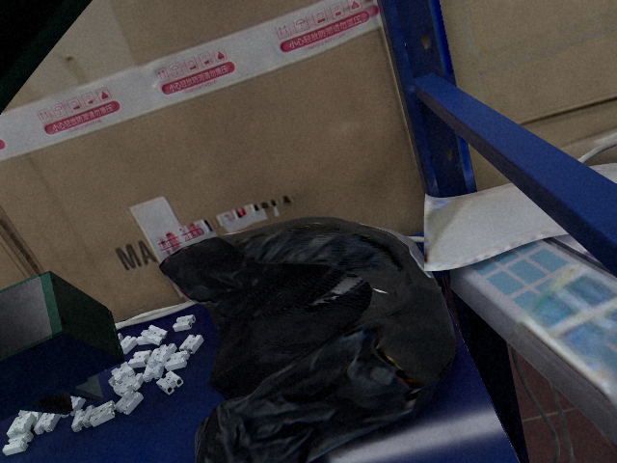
Going straight from the black plastic bag at 348,305 to the white h-shaped block at 82,419 covers 27.5 cm.
The real-world distance between the surface at 423,322 and the surface at 167,389 is approximately 25.6 cm.
The direct distance between the surface at 139,78 and the surface at 390,458 works out to 41.9 cm.
The photo places the white h-shaped block at 82,419 at a depth of 45.4 cm.
In camera coordinates, the surface at 390,458 has a depth of 32.1 cm.
